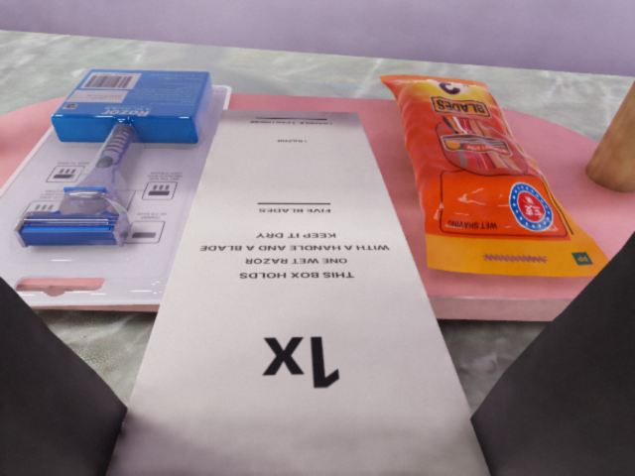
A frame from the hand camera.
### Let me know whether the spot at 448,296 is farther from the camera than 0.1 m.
Yes

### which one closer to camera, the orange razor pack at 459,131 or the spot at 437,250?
That's the spot at 437,250.

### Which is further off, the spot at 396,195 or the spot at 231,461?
Looks like the spot at 396,195.

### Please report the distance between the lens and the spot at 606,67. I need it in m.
0.451 m or so.

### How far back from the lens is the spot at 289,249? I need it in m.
That's 0.101 m.

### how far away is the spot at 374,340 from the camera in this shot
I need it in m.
Close to 0.080 m.

